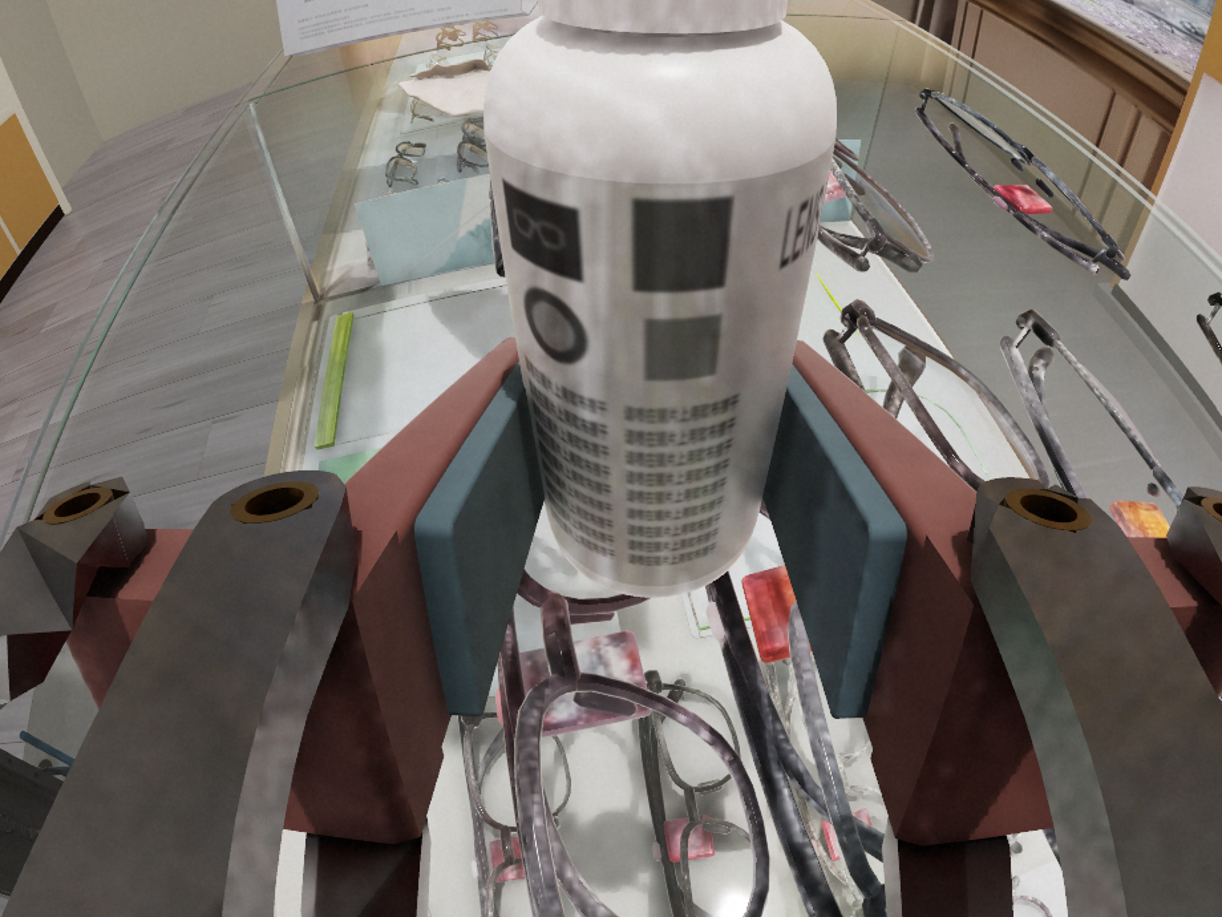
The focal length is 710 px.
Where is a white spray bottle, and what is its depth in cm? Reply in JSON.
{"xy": [680, 249], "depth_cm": 5.4}
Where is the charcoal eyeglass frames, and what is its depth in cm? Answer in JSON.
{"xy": [1020, 207], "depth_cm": 25.2}
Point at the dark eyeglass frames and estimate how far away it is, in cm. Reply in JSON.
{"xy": [1024, 383], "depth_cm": 18.0}
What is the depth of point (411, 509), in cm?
5.1
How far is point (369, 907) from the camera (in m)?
0.04
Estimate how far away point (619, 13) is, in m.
0.04
